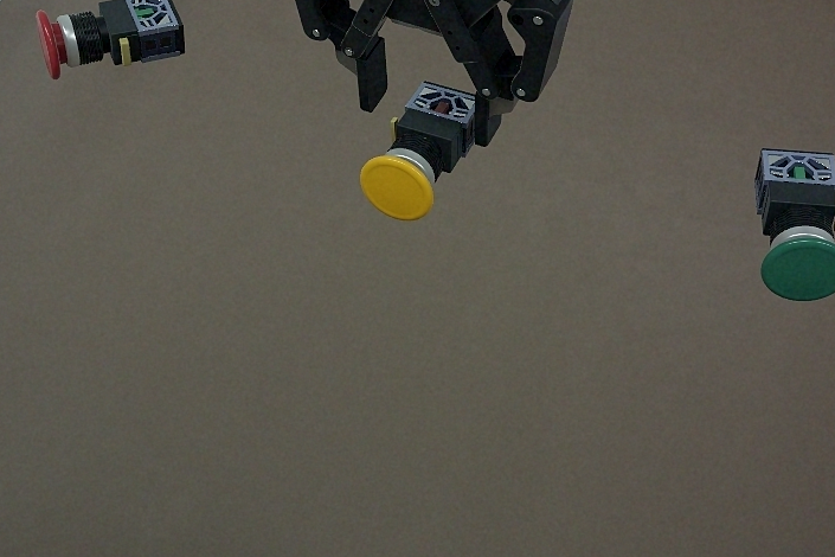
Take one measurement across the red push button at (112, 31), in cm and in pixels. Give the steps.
Physical span: about 7.9 cm
Edge pixels: (41, 45), (181, 19)
Span in pixels = sqrt((181 - 41)^2 + (45 - 19)^2) = 142 px
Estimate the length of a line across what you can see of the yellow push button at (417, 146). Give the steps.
Physical span: about 3.9 cm
Edge pixels: (390, 128), (452, 169)
Span in pixels = sqrt((452 - 390)^2 + (169 - 128)^2) = 74 px
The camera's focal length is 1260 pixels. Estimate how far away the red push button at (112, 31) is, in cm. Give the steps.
Depth = focal length * physical span / span in pixels = 1260 * 7.9 / 142 = 70.1 cm
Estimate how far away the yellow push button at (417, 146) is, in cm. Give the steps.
Depth = focal length * physical span / span in pixels = 1260 * 3.9 / 74 = 66.4 cm
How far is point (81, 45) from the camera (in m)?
0.70
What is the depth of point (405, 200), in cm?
62.9
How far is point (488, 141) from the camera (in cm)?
64.5
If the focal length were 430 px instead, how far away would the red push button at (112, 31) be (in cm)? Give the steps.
Depth = focal length * physical span / span in pixels = 430 * 7.9 / 142 = 23.9 cm
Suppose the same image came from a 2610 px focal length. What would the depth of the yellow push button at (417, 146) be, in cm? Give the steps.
Depth = focal length * physical span / span in pixels = 2610 * 3.9 / 74 = 137.6 cm
